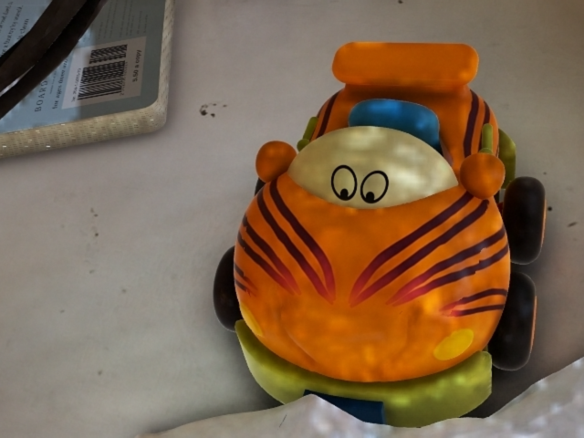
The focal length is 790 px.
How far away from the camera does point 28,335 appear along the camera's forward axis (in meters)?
0.282

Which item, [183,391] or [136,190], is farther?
[136,190]

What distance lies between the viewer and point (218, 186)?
1.063 feet

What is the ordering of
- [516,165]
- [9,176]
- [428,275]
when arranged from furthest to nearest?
[9,176], [516,165], [428,275]

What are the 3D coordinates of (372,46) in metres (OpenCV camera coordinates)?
(0.027, -0.057, 0.264)

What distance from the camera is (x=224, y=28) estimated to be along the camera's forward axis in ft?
1.366

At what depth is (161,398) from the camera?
25.3 cm

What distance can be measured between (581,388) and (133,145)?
21.9 cm

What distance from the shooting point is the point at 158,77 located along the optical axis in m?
0.364

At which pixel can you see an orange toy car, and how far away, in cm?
[406, 151], 21.6 cm

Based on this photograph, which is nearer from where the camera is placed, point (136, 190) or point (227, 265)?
point (227, 265)

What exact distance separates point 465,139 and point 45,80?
219 mm

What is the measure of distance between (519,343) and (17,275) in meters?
0.189

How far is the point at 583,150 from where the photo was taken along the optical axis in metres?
0.305

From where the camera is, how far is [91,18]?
148 millimetres

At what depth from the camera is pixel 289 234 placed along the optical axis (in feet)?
0.711

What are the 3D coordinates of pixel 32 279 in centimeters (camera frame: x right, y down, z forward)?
(-9.9, 2.3, 30.2)

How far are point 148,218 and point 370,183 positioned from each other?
0.428 feet
